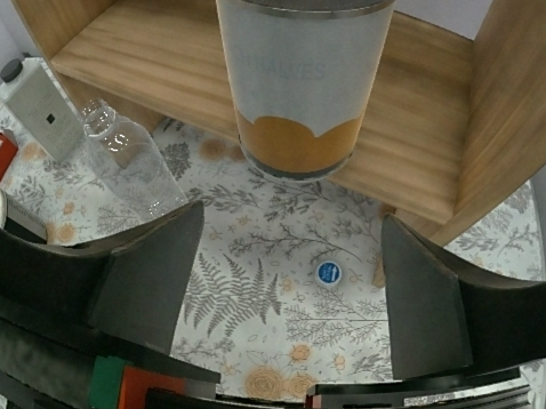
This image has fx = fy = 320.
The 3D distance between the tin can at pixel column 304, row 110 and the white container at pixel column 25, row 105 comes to 42.7 cm.
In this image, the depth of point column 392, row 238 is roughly 13.1 cm.
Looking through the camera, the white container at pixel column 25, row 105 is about 34.4 cm away.
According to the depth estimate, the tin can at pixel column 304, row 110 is 12.7 cm from the camera.
